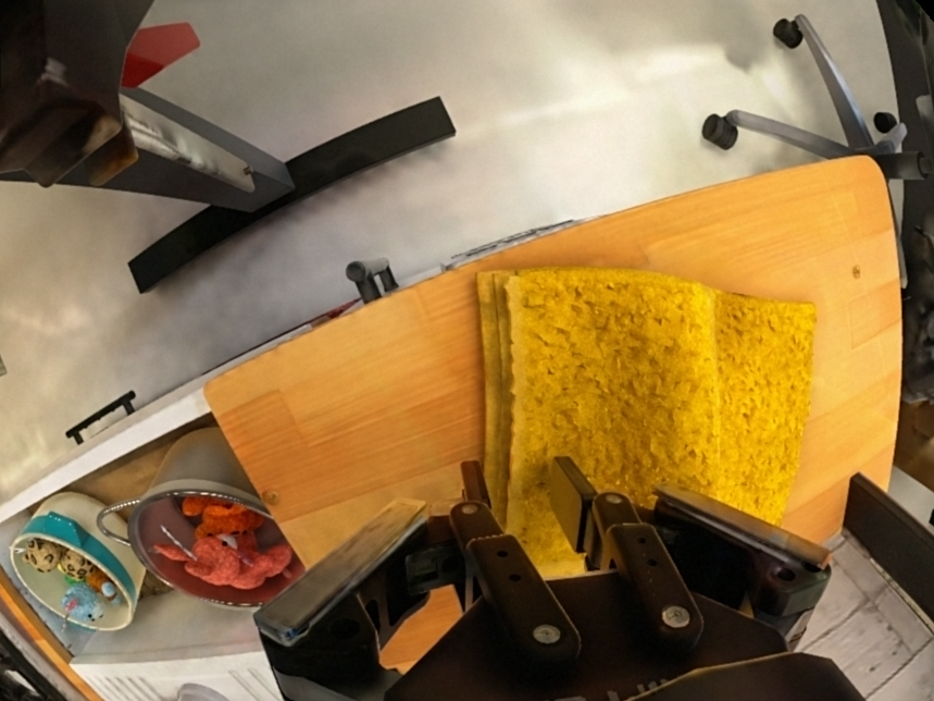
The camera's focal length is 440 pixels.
### How far to the side of the end effector does the pink plushie at (x=210, y=557) lie? I need it in centimetres.
17.3 centimetres left or so.

### Must the end effector translate rightward to align with the blue orange plushie at (x=82, y=602)?
No.

### Which way is pixel (x=129, y=438) from the gripper, left or right?
From what I can see, left.

### so is pixel (x=35, y=615) left of the tool tip or what
Yes.

### camera to the blue orange plushie at (x=82, y=602) distance pls
I need it in centimetres.
It's about 27.1 centimetres away.

### Does pixel (x=735, y=358) lie on the left-hand or right-hand side of the gripper?
My answer: right.

### Checking: how far is pixel (x=735, y=358) from my camera right now? I need it in centimetres.
Maybe 16.1 centimetres.

